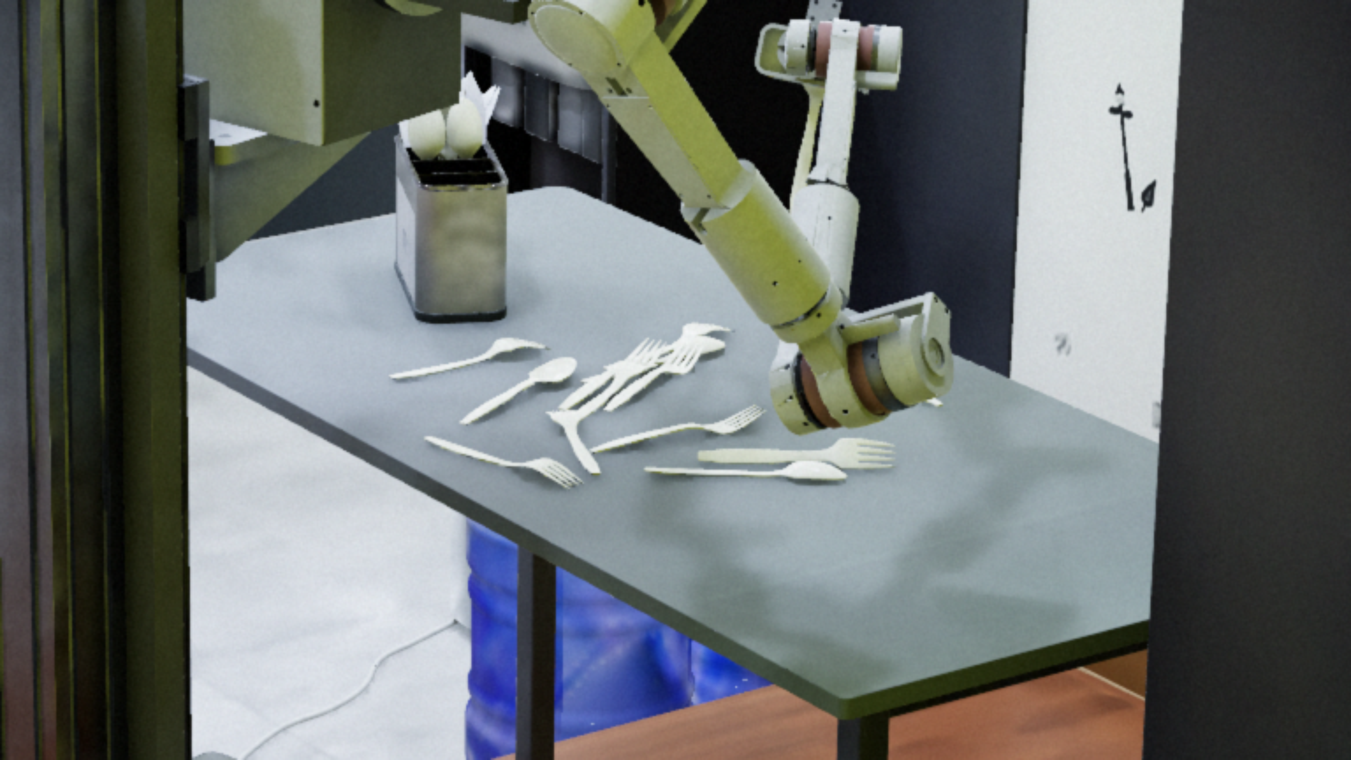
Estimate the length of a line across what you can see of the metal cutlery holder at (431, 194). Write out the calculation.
Actual size ≈ 16.0 cm
Edges: (451, 158), (451, 323)
Size in the image = 323 − 158 = 165 px
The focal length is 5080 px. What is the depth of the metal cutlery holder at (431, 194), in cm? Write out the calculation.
Depth = focal length × actual size / size in the image = 5080 × 16.0 / 165 = 492.6 cm
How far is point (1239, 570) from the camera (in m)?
3.768
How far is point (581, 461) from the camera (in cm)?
429.8
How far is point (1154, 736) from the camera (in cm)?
388.3
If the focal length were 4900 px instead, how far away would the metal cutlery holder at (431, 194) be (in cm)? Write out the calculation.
Depth = focal length × actual size / size in the image = 4900 × 16.0 / 165 = 475.2 cm
